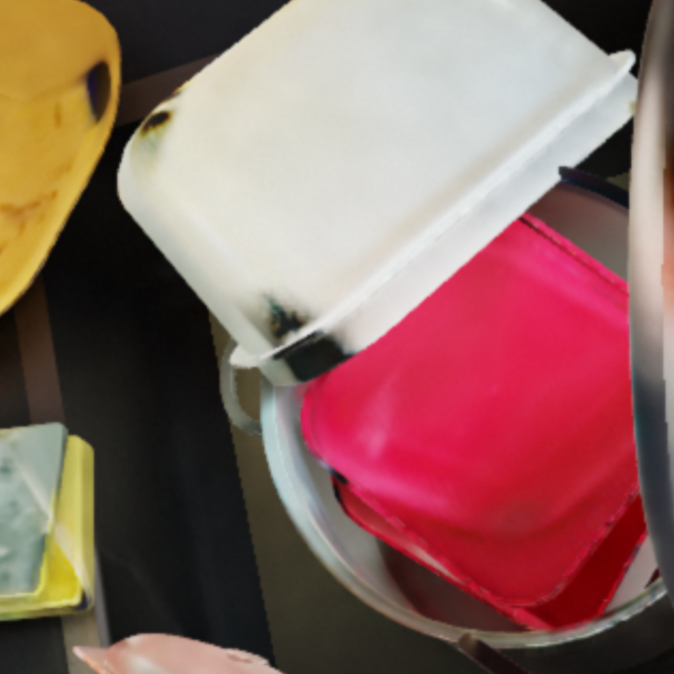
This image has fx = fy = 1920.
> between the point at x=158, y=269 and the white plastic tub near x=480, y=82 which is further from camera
The point at x=158, y=269
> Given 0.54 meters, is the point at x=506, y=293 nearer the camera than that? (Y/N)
N
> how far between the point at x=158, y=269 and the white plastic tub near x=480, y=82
~0.27 meters
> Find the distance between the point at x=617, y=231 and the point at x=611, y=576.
~0.18 meters
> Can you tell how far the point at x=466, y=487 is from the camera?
~0.85 meters
